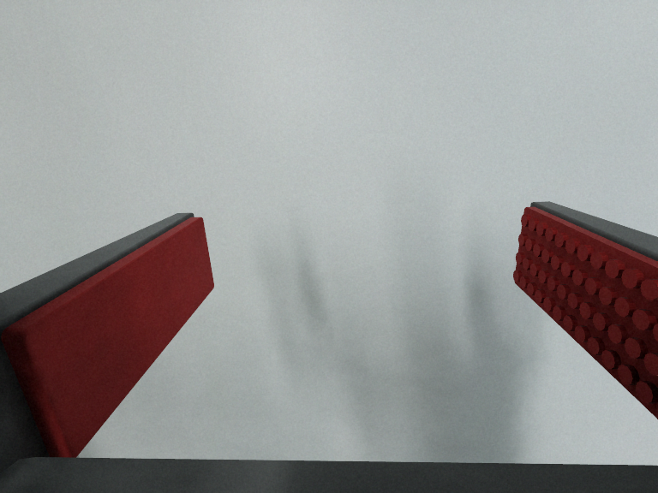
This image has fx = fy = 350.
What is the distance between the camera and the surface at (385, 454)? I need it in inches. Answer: ~9.8 inches
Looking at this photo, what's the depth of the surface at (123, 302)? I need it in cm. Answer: ~6.1 centimetres
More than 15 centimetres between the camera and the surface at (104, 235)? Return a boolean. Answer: true
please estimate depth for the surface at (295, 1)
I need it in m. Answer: ~0.160 metres
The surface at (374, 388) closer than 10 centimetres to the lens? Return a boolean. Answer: false
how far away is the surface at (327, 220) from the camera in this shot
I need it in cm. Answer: ~19.4 centimetres
